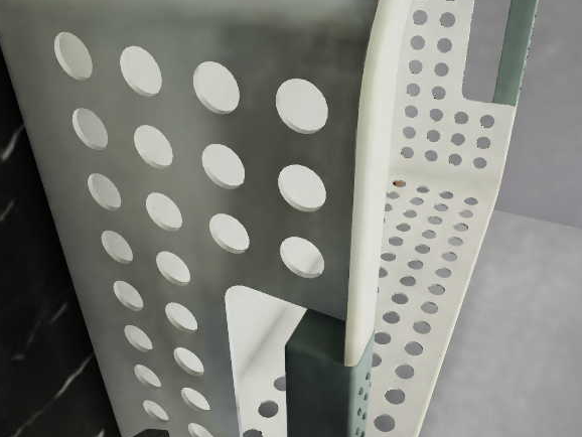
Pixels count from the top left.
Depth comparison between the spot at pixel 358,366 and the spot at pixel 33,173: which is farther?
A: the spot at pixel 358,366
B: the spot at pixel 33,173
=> B
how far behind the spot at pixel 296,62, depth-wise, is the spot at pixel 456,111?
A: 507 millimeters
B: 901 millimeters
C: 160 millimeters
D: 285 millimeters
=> D
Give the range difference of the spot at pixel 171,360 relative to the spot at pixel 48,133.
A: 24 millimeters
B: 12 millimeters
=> A
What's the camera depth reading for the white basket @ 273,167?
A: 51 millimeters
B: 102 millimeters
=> B
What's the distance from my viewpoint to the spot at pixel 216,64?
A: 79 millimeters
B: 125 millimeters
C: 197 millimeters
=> C
